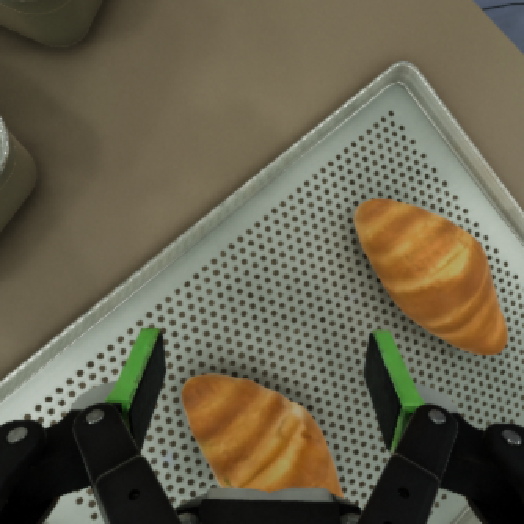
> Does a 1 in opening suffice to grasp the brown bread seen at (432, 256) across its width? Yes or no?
No
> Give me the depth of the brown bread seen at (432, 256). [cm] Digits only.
24.1
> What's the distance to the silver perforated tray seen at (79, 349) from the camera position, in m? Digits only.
0.242
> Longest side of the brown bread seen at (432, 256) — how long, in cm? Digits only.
13.2
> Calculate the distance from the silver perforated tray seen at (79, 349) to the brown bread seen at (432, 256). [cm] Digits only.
23.9
